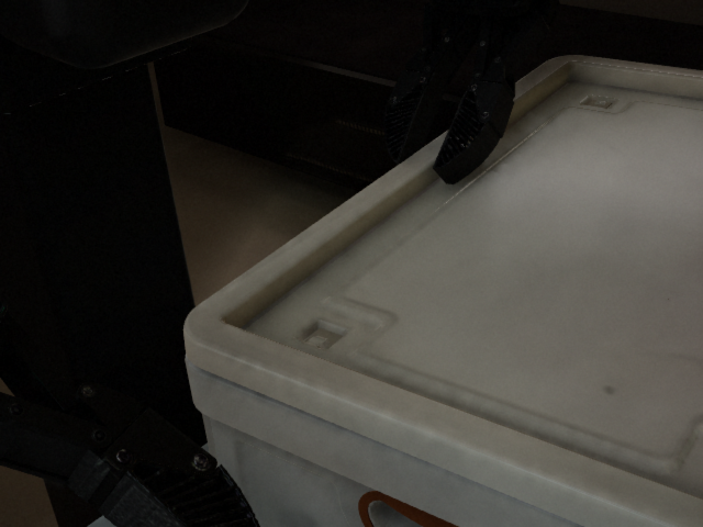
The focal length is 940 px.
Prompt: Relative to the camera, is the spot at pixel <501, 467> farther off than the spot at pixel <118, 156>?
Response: No

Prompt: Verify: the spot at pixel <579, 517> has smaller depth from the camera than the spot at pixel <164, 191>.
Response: Yes

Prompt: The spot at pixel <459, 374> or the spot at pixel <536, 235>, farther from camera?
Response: The spot at pixel <536, 235>

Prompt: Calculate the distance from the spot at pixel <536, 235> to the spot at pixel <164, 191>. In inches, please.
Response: 16.5 inches

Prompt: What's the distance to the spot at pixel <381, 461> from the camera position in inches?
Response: 17.3 inches

